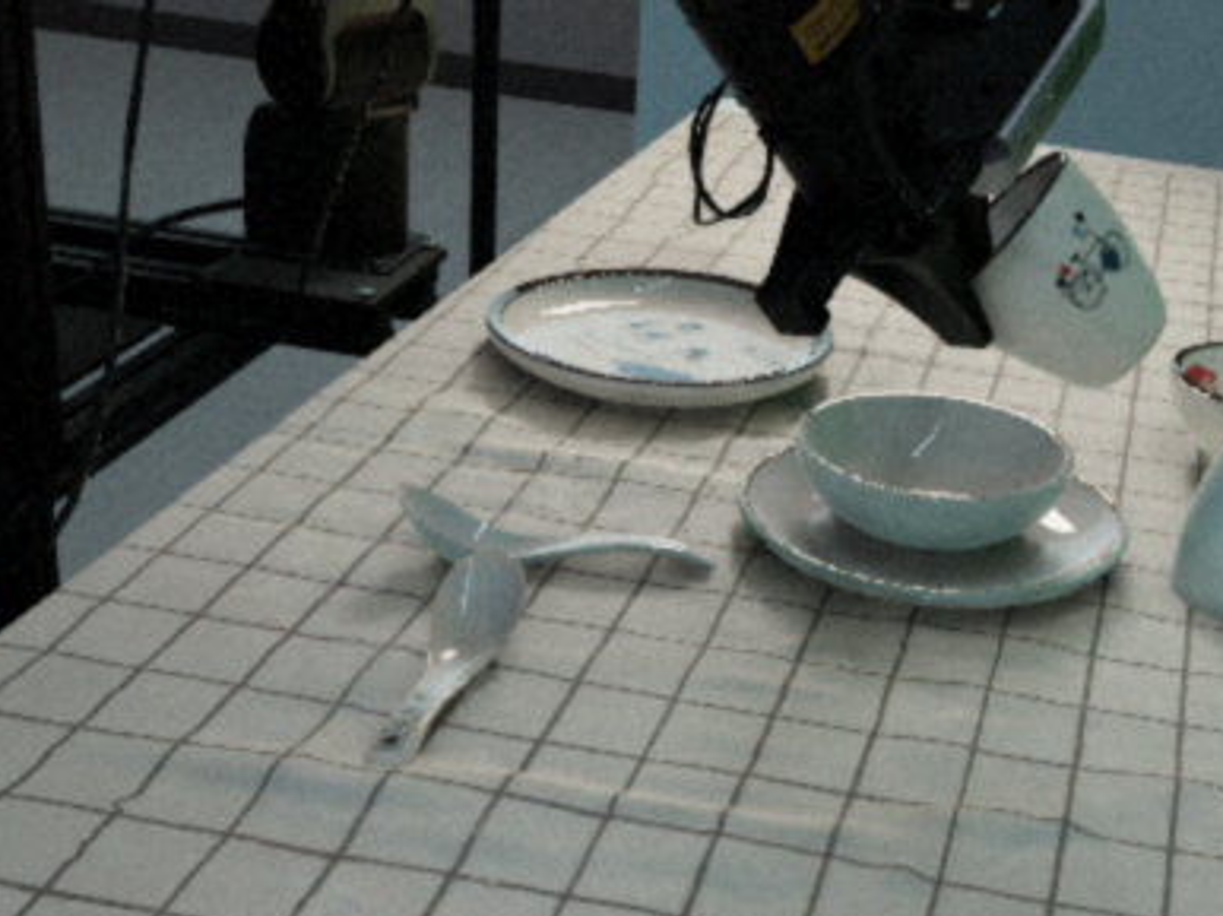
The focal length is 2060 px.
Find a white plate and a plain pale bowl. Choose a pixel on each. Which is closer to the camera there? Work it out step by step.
White plate: at (641, 362), depth ≈ 111.1 cm
Plain pale bowl: at (860, 451), depth ≈ 97.5 cm
Compare the depths: 97.5 < 111.1
Closer to the camera: plain pale bowl
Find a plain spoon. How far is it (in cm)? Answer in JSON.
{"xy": [461, 534], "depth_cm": 89.6}
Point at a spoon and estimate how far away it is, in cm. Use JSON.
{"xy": [454, 645], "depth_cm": 81.6}
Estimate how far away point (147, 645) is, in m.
0.797
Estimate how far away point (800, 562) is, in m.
0.881
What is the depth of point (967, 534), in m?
0.890
